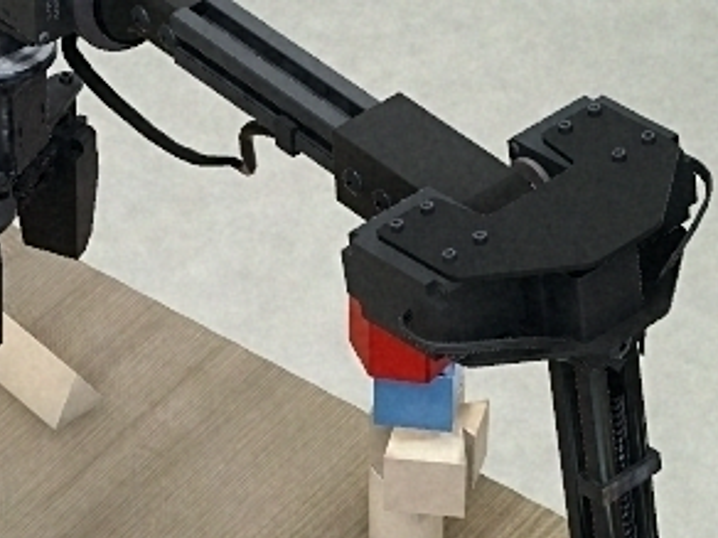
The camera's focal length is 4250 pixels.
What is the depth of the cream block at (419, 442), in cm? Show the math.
Physical size ~ 4.6 cm
Opposite edges: (369, 442), (486, 442)
Apparent size = 486 - 369 = 117 px
Distance from the camera = focal length * physical size / apparent size = 4250 * 4.6 / 117 = 167.1 cm
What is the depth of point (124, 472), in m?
1.72
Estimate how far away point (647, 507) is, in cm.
130.3
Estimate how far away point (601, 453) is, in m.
1.28
